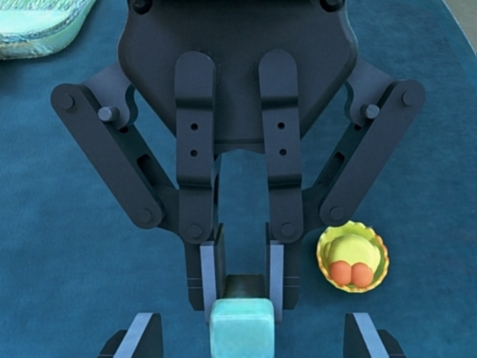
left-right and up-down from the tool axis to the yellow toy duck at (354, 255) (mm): right 60 and down 17
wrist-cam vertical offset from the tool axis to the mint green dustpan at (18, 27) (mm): up 141
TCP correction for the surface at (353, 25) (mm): right 104 and up 149
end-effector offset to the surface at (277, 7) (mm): right 8, up 110 and forward 17
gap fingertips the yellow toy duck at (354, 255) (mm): 109
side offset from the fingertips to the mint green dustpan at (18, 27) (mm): left 237
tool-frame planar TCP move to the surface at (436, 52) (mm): right 184 and up 118
